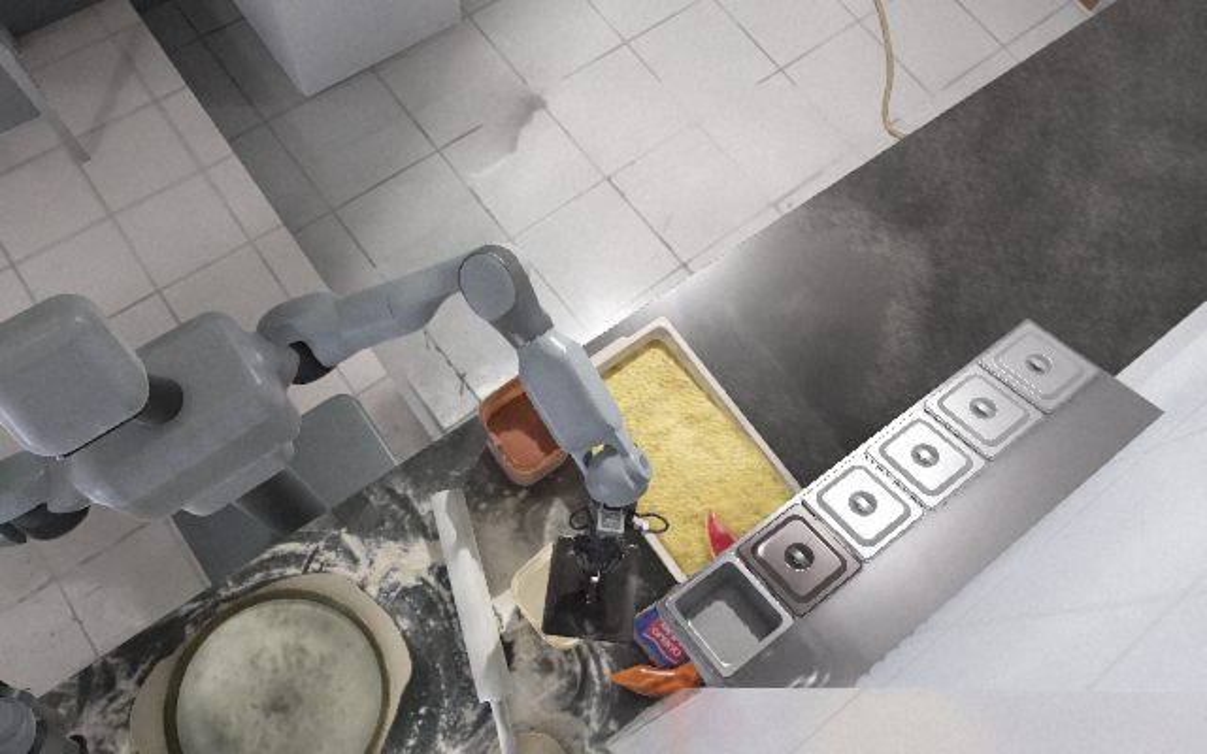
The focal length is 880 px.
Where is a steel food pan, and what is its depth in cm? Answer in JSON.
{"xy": [755, 617], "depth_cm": 159.4}
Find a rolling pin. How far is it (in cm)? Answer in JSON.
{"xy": [457, 532], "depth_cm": 175.5}
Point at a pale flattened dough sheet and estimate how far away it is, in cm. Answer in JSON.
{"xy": [395, 655], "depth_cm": 172.5}
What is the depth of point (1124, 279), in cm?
220.7
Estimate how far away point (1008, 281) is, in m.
2.168
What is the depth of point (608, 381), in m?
1.910
